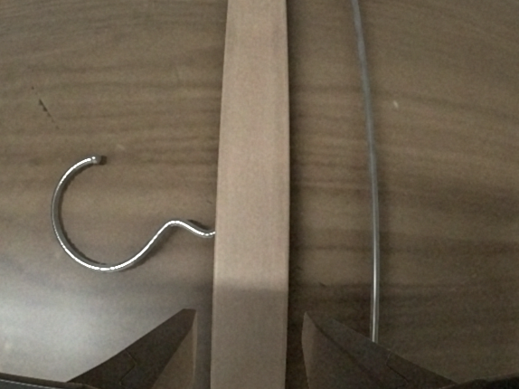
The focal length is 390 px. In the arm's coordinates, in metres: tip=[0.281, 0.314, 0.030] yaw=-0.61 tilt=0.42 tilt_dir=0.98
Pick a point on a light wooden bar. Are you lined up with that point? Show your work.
Light wooden bar: at (264, 278)
Going straight down, the gripper lands at: (245, 320)
Offset right in the picture ~ 0.006 m
Offset up in the picture ~ 0.015 m
Picture right, in the arm's axes = (cos(yaw), sin(yaw)) = (cos(-0.61), sin(-0.61)) = (0.820, -0.573)
Picture up, in the arm's axes = (-sin(yaw), cos(yaw)) = (0.573, 0.820)
Move = offset right * picture right + offset up * picture up = 0.006 * (0.820, -0.573) + 0.015 * (0.573, 0.820) = (0.014, 0.009) m
Goal = tip + move = (0.281, 0.314) + (0.014, 0.009) = (0.295, 0.323) m
Length of the move = sqrt(0.014**2 + 0.009**2) = 0.017 m
Lined up (within 0.02 m)? 0.017 < 0.02, so yes
